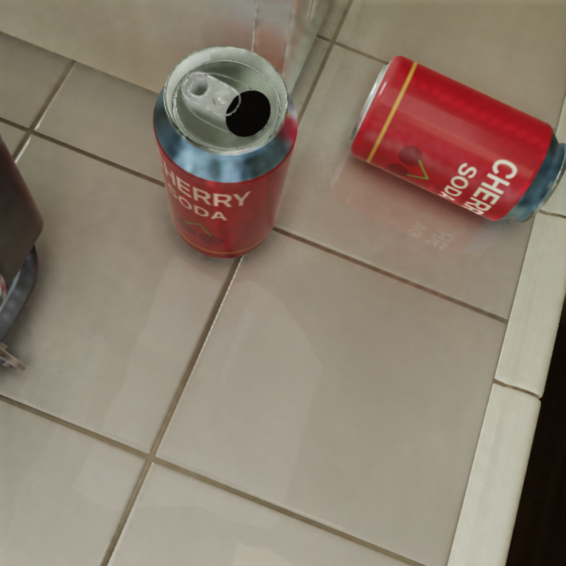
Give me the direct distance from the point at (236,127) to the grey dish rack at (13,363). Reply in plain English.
As the crow flies, the point at (236,127) to the grey dish rack at (13,363) is 0.168 metres.
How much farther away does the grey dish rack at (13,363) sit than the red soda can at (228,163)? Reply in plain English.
The range offset of the grey dish rack at (13,363) beyond the red soda can at (228,163) is 0.048 metres.
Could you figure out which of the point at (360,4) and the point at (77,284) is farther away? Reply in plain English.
Of the point at (360,4) and the point at (77,284), the more remote from the camera is the point at (360,4).
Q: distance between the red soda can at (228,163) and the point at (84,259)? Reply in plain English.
The vector from the red soda can at (228,163) to the point at (84,259) has a length of 0.143 metres.
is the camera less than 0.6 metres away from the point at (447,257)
Yes
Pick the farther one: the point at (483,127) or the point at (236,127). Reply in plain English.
Comparing the point at (483,127) with the point at (236,127), the object at greater depth is the point at (483,127).
